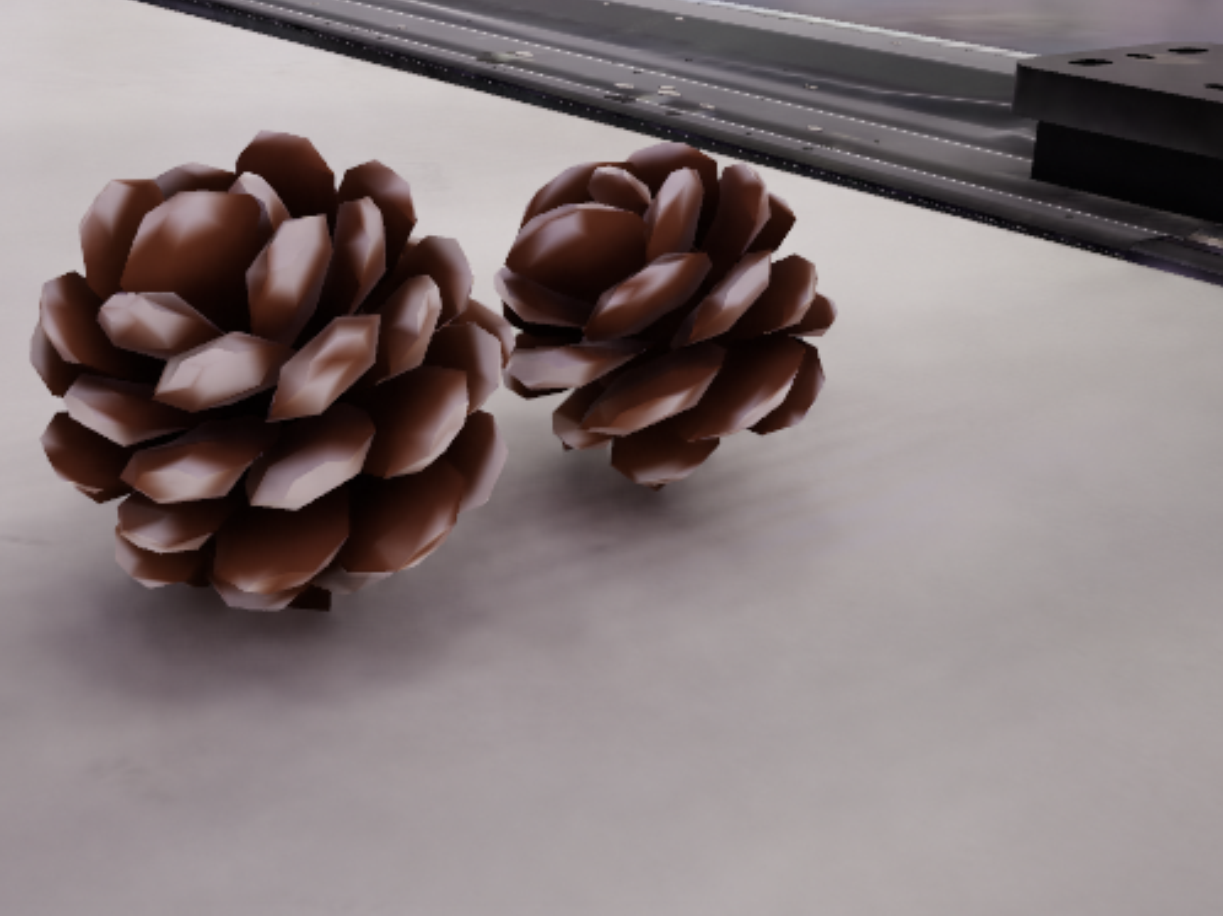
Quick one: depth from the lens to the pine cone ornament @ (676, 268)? 16.0 centimeters
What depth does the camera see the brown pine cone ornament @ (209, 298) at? 13.5 centimeters
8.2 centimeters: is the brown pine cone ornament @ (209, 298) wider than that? No
